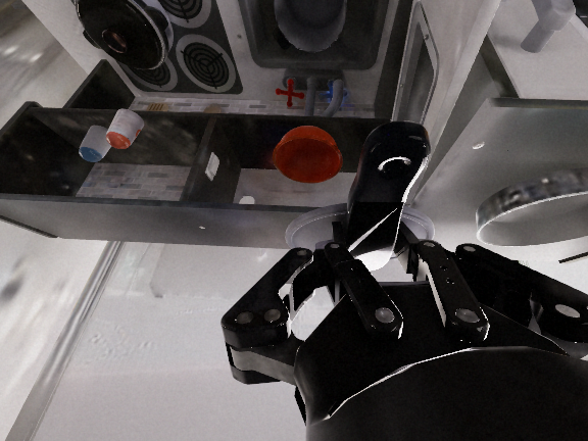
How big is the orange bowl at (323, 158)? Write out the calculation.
Real size: about 10.5 cm
Opposite edges: (285, 134), (330, 178)
Size in the image = sqrt((330 - 285)^2 + (178 - 134)^2) = 63 px
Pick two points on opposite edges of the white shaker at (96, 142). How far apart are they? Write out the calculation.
Real size: about 6.2 cm
Opposite edges: (88, 161), (104, 127)
Size in the image = sqrt((104 - 88)^2 + (161 - 127)^2) = 38 px
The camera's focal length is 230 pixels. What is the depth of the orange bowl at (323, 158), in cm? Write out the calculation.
Distance = focal length * real size / size in the image = 230 * 10.5 / 63 = 38.3 cm
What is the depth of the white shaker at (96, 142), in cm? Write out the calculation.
Distance = focal length * real size / size in the image = 230 * 6.2 / 38 = 37.5 cm
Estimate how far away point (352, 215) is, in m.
0.137
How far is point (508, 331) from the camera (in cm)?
7.3
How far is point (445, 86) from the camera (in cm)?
15.0
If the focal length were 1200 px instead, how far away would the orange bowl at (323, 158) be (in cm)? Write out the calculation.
Distance = focal length * real size / size in the image = 1200 * 10.5 / 63 = 200.0 cm
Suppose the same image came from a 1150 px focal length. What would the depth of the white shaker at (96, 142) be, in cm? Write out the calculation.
Distance = focal length * real size / size in the image = 1150 * 6.2 / 38 = 187.6 cm
